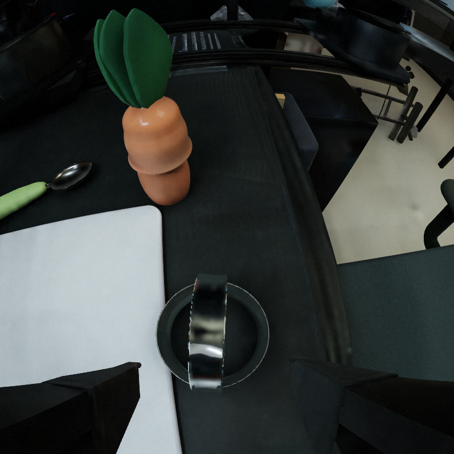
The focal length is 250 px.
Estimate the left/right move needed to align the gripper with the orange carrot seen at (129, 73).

Left by 1.5 inches.

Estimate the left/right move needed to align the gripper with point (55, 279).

Left by 4.6 inches.

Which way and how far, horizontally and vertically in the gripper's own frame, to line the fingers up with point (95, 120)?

Left by 5.2 inches, up by 6.1 inches.

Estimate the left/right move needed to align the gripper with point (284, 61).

Right by 3.6 inches.

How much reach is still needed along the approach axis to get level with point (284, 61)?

~9.3 inches.

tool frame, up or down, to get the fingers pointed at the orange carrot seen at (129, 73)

Up.

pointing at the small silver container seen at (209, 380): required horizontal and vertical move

Left by 0.1 inches, down by 0.4 inches.

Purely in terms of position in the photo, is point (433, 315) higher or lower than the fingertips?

Higher.

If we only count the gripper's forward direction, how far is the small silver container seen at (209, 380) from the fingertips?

~0.4 inches.

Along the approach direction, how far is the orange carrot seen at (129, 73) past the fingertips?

~1.5 inches.

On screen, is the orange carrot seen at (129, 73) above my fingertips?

Yes.

